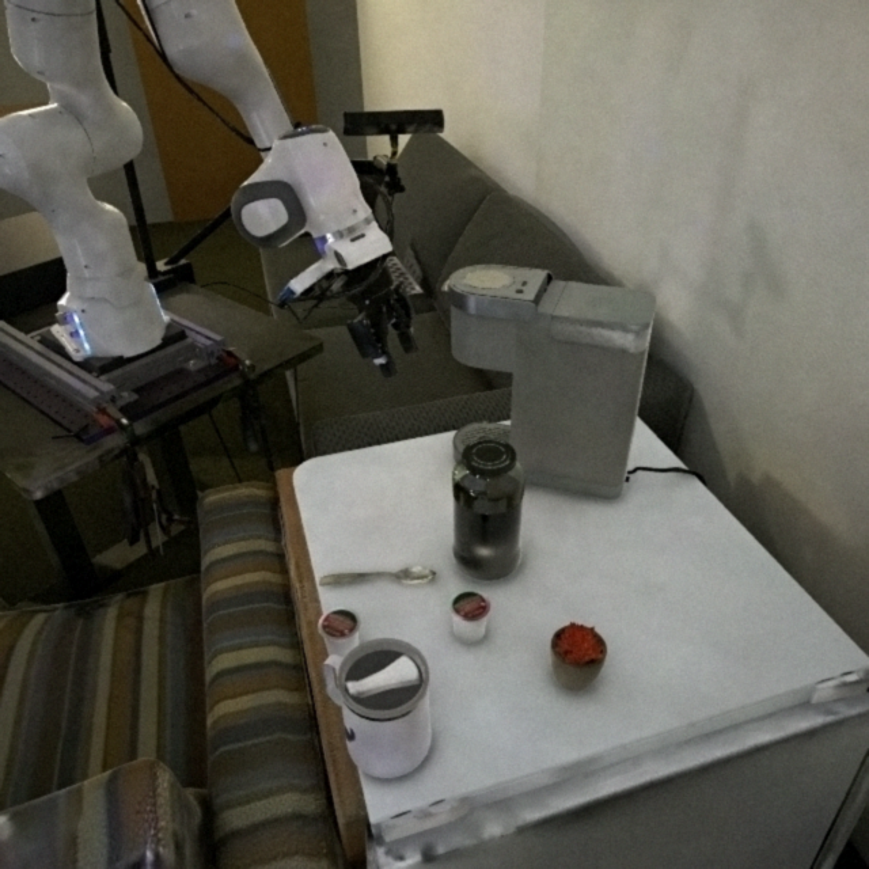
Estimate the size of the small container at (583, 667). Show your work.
Real size ≈ 7.3 cm
Edge pixels: (578, 624), (578, 691)
Size in pixels = 691 − 624 = 67 px
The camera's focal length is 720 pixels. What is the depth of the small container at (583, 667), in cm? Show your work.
Distance from the camera = focal length × real size ÷ size in pixels = 720 × 7.3 ÷ 67 = 78.4 cm
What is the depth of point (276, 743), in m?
0.819
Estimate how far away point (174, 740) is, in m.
1.030
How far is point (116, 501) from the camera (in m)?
2.153
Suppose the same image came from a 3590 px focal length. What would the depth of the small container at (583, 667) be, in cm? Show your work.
Distance from the camera = focal length × real size ÷ size in pixels = 3590 × 7.3 ÷ 67 = 391.1 cm
